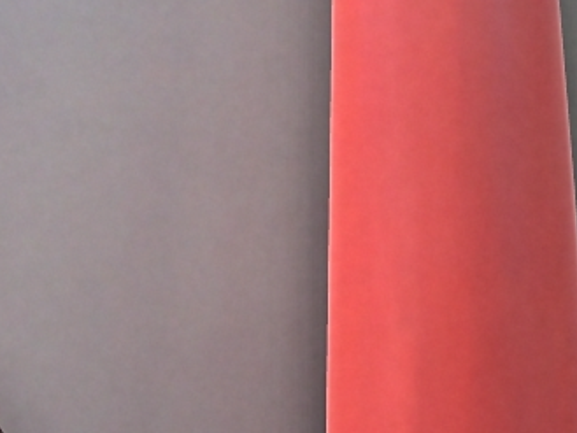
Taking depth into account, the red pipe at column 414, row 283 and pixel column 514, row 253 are 0.8 cm apart.
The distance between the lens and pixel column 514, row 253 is 8.4 cm.
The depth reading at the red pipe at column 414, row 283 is 8.4 cm.
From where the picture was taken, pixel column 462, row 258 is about 8.4 cm away.
